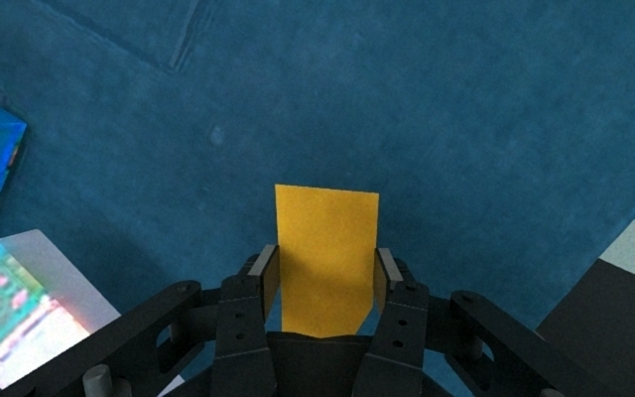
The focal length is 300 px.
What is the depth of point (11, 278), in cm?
18.8
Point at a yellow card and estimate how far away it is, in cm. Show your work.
Position in the image: (337, 271)
Edges: (279, 260), (374, 265)
Span in the image = √((374 − 279)² + (265 − 260)²) = 95 px
Physical span ≈ 4.8 cm
Depth = focal length × physical span ÷ span in the image = 300 × 4.8 ÷ 95 = 15.2 cm
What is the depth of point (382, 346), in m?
0.07
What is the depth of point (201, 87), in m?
0.26
